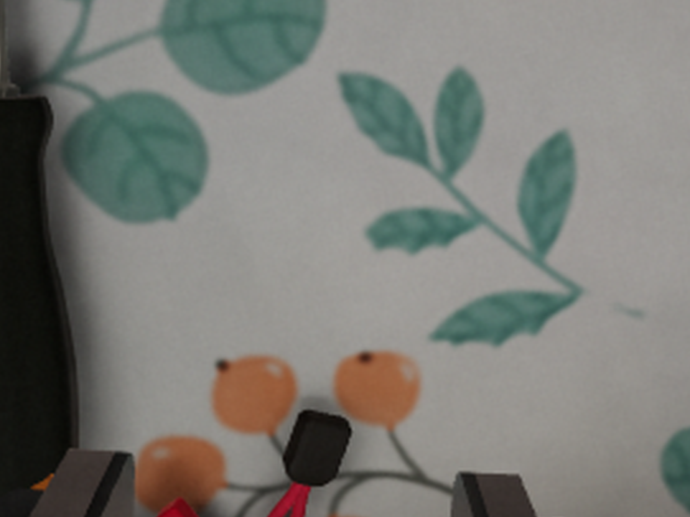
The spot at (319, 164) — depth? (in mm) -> Roughly 307 millimeters.
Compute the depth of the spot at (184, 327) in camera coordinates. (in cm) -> 31.5 centimeters or so.
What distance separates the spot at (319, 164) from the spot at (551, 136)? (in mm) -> 52 millimeters or so.
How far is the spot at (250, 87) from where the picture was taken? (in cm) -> About 30.4 centimeters from the camera.
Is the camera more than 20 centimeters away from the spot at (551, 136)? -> yes
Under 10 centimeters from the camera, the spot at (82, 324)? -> no
